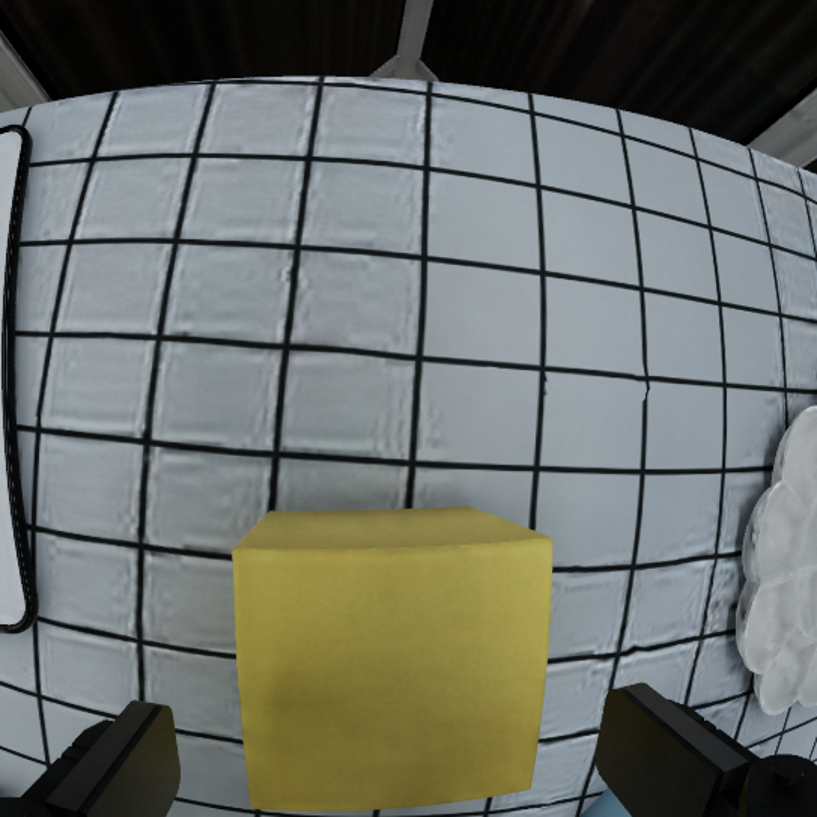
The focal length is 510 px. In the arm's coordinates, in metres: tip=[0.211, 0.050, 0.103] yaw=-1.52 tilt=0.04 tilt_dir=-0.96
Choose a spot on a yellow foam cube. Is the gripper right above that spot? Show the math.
Yellow foam cube: pixel (346, 619)
Where the gripper would land: (385, 706)
Gap right in the picture ~ -0.009 m
Gap up in the picture ~ 0.022 m
Picture right, in the arm's axes = (cos(yaw), sin(yaw)) = (cos(-1.52), sin(-1.52)) = (0.051, -0.999)
Picture up, in the arm's axes = (-sin(yaw), cos(yaw)) = (0.999, 0.051)
Move = gap right * picture right + gap up * picture up = -0.009 * (0.051, -0.999) + 0.022 * (0.999, 0.051) = (0.022, 0.010) m
Target = tip + move = (0.211, 0.050) + (0.022, 0.010) = (0.233, 0.060) m
Distance to move = sqrt(0.022**2 + 0.010**2) = 0.024 m
Lined up (within 0.02 m)? 0.024 >= 0.02, so no
